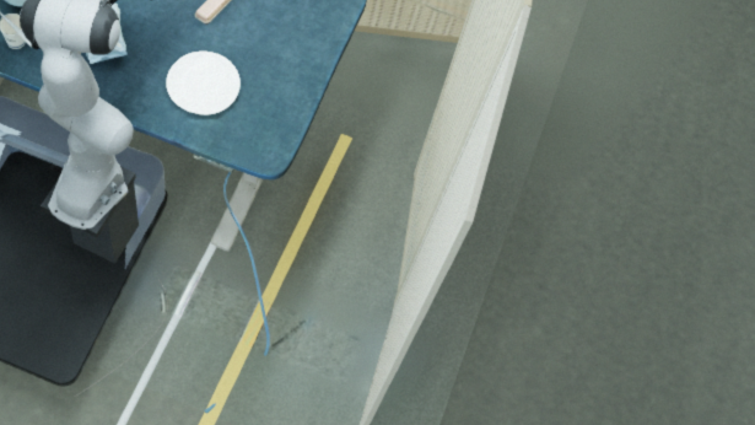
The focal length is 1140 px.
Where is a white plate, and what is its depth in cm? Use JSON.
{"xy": [210, 70], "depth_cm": 323.6}
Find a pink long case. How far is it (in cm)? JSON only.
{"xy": [208, 7], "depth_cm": 330.4}
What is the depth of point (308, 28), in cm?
332.6
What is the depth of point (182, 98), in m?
3.185
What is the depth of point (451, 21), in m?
4.092
